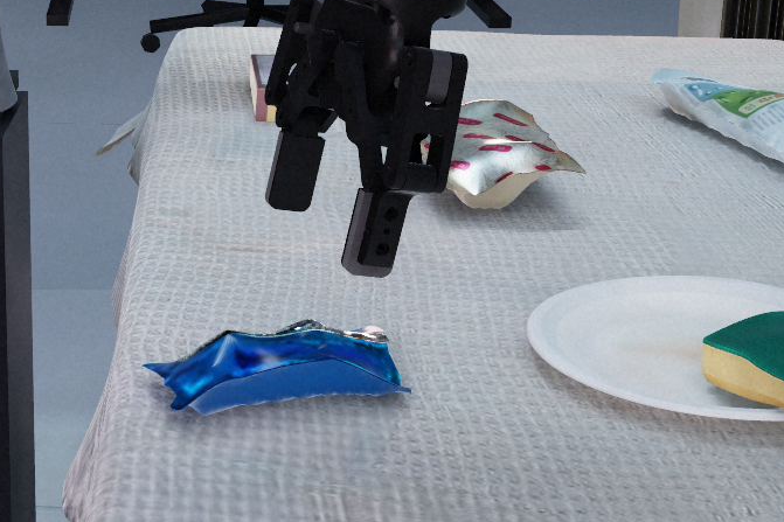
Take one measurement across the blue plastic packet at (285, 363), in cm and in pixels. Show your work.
True size: about 11.2 cm
Edge pixels: (161, 377), (388, 353)
Apparent size = sqrt((388 - 161)^2 + (377 - 353)^2) = 228 px
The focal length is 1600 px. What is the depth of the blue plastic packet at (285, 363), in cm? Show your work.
Depth = focal length * true size / apparent size = 1600 * 11.2 / 228 = 78.6 cm
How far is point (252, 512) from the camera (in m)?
0.647
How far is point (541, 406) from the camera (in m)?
0.744
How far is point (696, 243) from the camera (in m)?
0.965
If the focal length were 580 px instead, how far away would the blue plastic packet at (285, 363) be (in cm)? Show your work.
Depth = focal length * true size / apparent size = 580 * 11.2 / 228 = 28.5 cm
